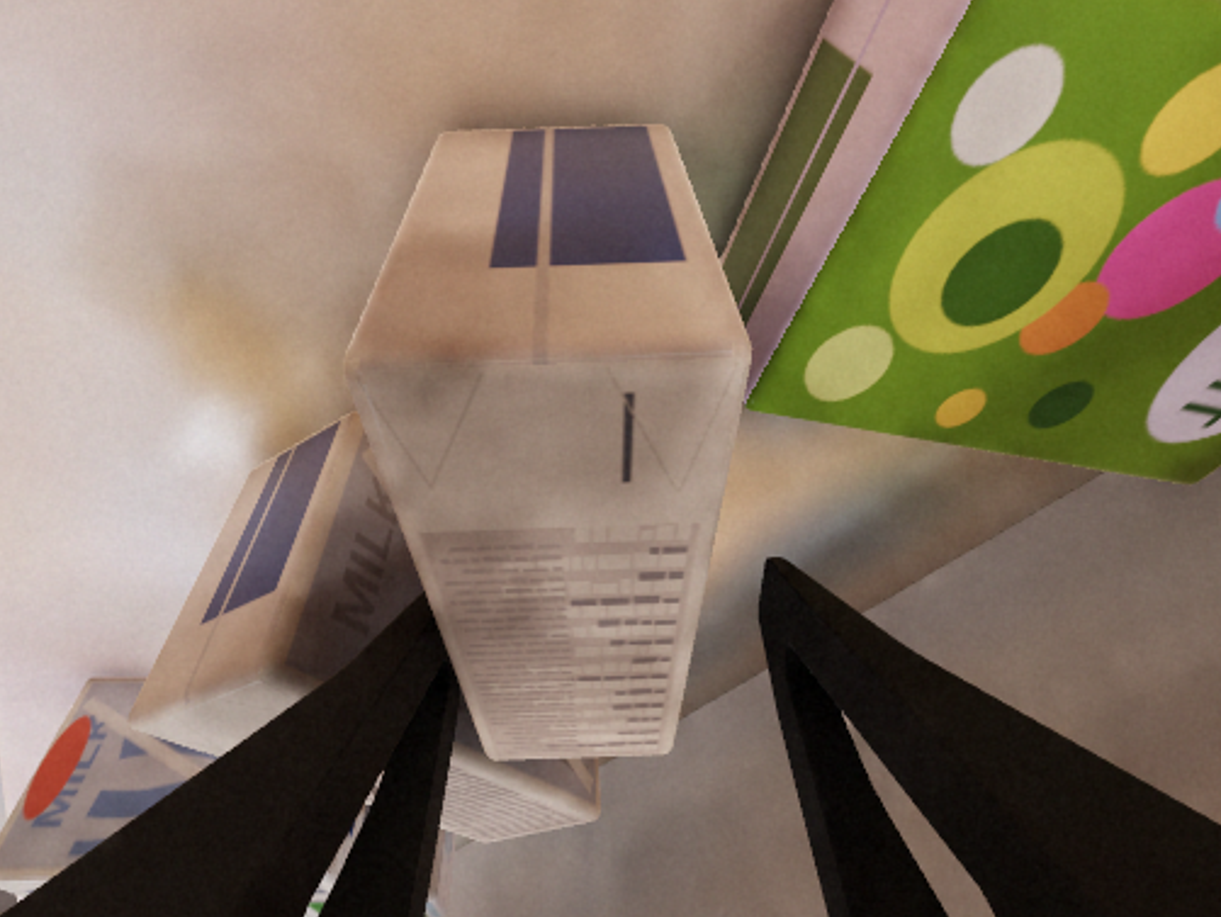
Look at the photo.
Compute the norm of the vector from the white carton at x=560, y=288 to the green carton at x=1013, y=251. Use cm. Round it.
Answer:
6
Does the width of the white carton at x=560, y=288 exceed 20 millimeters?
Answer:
yep
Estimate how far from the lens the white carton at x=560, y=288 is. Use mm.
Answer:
64
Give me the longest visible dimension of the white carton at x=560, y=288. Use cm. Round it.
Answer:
11
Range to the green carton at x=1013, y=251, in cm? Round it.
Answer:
8
